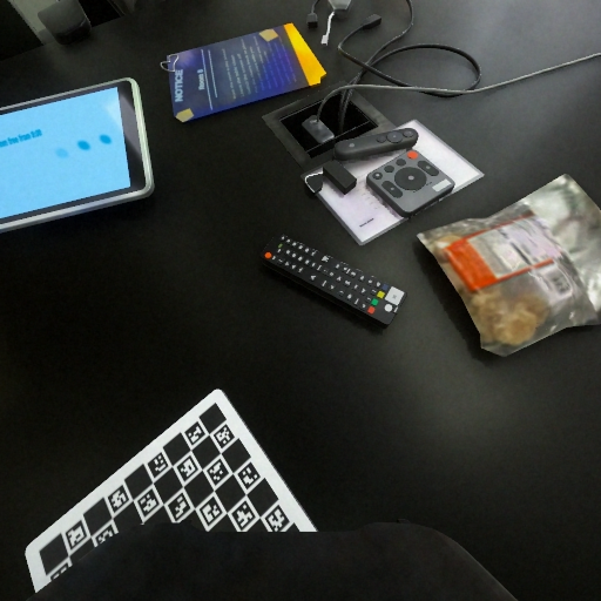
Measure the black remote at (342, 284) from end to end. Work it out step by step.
Physical size ≈ 16.1 cm
Edge pixels: (266, 246), (397, 312)
Size in pixels = √((397 - 266)² + (312 - 246)²) = 147 px
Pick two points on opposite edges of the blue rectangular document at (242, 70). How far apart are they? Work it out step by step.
Physical size ≈ 26.8 cm
Edge pixels: (170, 91), (310, 51)
Size in pixels = √((310 - 170)² + (91 - 51)²) = 146 px
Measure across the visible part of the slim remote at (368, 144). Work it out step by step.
Physical size ≈ 11.8 cm
Edge pixels: (333, 152), (418, 135)
Size in pixels = √((418 - 333)² + (152 - 135)²) = 87 px
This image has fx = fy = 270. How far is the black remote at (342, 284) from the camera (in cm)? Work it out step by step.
Depth = focal length · physical size / size in pixels = 270 · 16.1 / 147 = 29.6 cm
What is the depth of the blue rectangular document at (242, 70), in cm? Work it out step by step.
Depth = focal length · physical size / size in pixels = 270 · 26.8 / 146 = 49.6 cm
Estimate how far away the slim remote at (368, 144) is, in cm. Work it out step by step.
Depth = focal length · physical size / size in pixels = 270 · 11.8 / 87 = 36.6 cm
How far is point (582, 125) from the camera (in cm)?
38.0
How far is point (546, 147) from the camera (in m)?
0.369
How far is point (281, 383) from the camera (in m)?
0.274
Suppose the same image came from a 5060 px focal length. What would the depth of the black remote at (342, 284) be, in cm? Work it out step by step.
Depth = focal length · physical size / size in pixels = 5060 · 16.1 / 147 = 554.2 cm
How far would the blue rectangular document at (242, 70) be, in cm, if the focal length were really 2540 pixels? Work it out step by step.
Depth = focal length · physical size / size in pixels = 2540 · 26.8 / 146 = 466.2 cm
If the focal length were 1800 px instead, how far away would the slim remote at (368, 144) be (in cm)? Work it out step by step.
Depth = focal length · physical size / size in pixels = 1800 · 11.8 / 87 = 244.1 cm
